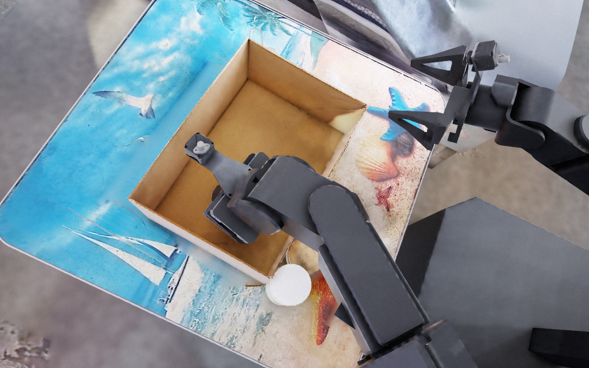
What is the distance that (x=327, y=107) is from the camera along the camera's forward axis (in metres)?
0.624

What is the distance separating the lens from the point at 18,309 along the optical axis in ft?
3.014

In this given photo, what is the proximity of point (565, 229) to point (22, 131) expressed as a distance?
5.259 ft

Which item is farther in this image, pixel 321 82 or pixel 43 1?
pixel 43 1

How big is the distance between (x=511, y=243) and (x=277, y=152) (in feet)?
2.015

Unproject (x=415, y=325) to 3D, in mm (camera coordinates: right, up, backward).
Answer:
(99, -115, -313)

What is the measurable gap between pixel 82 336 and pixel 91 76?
2.304ft

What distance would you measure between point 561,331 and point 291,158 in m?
0.714

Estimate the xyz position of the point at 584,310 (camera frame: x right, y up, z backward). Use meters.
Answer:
(0.654, -0.285, -0.862)

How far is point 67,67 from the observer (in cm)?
111.5

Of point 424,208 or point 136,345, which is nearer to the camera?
point 136,345

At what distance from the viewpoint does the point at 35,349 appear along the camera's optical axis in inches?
35.42

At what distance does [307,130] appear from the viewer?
660 mm

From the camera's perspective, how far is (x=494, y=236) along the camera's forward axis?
0.885m

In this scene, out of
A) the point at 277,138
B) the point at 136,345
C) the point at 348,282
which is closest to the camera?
the point at 348,282

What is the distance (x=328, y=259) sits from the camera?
0.350 meters

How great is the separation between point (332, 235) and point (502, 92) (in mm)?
325

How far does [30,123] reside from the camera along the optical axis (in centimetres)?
105.3

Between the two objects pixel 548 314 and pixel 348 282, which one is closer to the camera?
pixel 348 282

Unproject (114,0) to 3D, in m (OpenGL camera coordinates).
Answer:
(-0.553, 0.566, -1.203)

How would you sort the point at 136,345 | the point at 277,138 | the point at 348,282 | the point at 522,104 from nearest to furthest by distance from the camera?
the point at 348,282, the point at 522,104, the point at 277,138, the point at 136,345

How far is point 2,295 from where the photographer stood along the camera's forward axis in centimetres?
92.3

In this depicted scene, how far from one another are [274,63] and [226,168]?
21.5cm
